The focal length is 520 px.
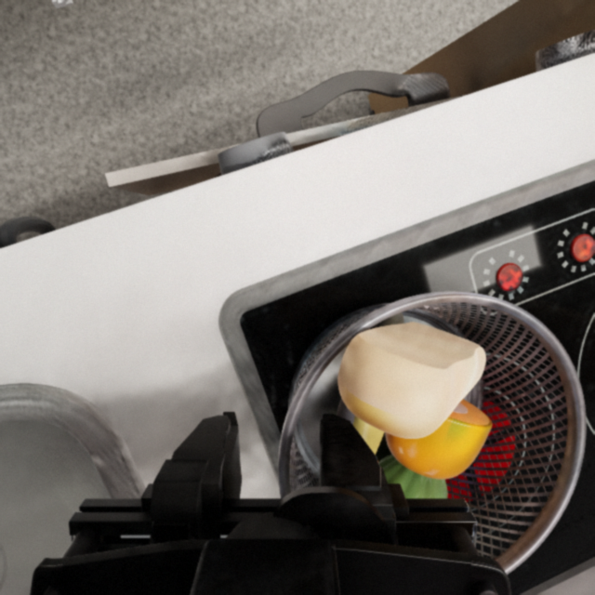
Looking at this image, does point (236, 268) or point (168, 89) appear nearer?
point (236, 268)

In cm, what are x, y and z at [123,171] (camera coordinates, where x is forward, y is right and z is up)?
(29.5, -10.0, 7.2)

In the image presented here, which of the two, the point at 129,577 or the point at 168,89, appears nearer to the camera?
the point at 129,577

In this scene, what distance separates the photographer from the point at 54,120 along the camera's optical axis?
0.79 meters

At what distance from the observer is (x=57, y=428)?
0.849 feet

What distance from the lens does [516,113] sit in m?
0.21

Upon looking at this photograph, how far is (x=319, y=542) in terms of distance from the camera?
10.9cm

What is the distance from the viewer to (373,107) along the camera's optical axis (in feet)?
2.84

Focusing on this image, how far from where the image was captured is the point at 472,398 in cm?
22.4

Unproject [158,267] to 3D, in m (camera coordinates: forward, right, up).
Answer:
(0.194, -0.052, 0.011)

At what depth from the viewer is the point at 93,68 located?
2.574 feet

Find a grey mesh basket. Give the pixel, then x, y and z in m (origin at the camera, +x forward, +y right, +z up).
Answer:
(321, 369), at (0.155, 0.007, -0.022)

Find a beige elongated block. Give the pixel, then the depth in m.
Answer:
(389, 365), 0.127 m

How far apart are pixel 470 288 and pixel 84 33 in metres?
0.79

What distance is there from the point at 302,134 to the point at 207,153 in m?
0.06

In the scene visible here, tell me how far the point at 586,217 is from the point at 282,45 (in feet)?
2.40

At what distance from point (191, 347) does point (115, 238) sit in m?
0.05

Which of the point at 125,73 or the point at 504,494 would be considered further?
the point at 125,73

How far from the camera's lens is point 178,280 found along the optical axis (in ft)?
0.65
